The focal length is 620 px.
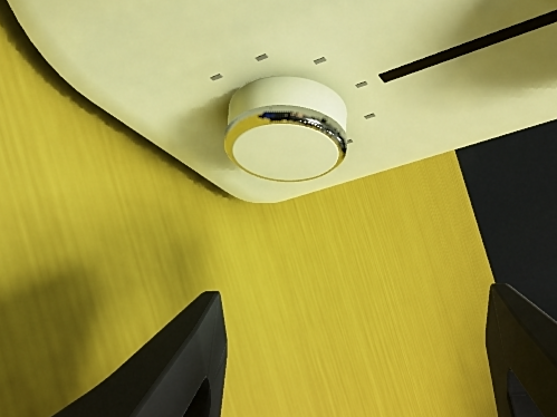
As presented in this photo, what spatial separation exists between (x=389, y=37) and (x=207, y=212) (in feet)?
0.289

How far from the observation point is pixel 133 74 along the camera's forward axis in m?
0.137

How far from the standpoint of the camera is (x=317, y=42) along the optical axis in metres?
0.125

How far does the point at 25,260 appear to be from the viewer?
0.451 feet

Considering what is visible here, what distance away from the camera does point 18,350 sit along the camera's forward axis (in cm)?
13.3

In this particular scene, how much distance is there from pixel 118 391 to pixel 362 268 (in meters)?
0.198

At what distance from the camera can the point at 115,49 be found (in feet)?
0.433

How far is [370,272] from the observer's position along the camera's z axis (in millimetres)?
277

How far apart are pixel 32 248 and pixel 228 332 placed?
66 mm

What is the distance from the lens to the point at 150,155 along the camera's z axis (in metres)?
0.175

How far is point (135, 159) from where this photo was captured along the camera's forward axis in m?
0.170

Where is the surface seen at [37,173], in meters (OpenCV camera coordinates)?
(-0.052, -0.008, 0.144)

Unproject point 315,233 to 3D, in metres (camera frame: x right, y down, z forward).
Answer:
(0.015, 0.009, 0.243)

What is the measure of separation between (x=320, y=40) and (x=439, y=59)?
0.026 metres

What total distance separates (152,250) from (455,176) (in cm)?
31.2

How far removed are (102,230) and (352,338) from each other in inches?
4.94

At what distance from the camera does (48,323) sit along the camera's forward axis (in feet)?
0.457

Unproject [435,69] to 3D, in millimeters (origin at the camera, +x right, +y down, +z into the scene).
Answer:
(34, -30, 130)
